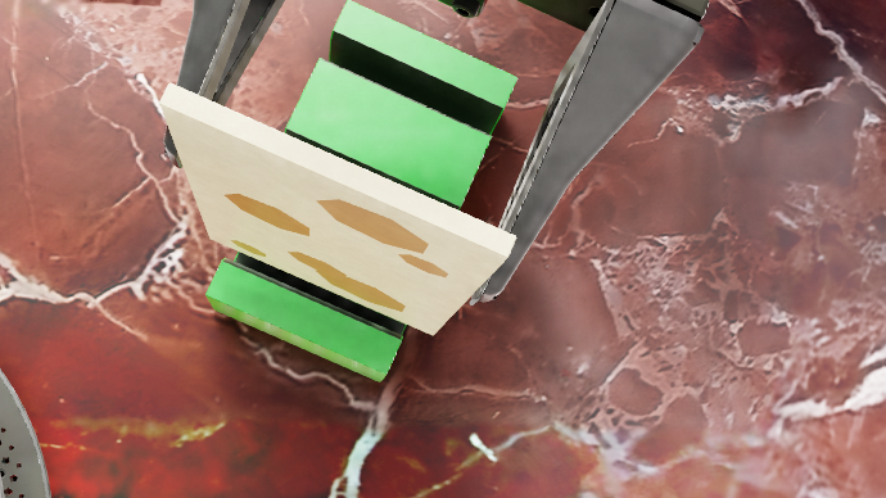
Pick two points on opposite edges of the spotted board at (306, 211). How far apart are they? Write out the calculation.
True size ≈ 7.6 cm
Endpoints: (178, 155), (478, 288)
Apparent size = sqrt((478 - 178)^2 + (288 - 155)^2) = 328 px
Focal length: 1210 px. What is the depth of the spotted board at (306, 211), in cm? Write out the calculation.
Depth = focal length * true size / apparent size = 1210 * 7.6 / 328 = 28.0 cm
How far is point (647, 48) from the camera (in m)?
0.278
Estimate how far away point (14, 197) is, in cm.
42.3
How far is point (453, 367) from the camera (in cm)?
43.6
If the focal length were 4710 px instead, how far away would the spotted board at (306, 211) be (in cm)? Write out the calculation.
Depth = focal length * true size / apparent size = 4710 * 7.6 / 328 = 109.1 cm
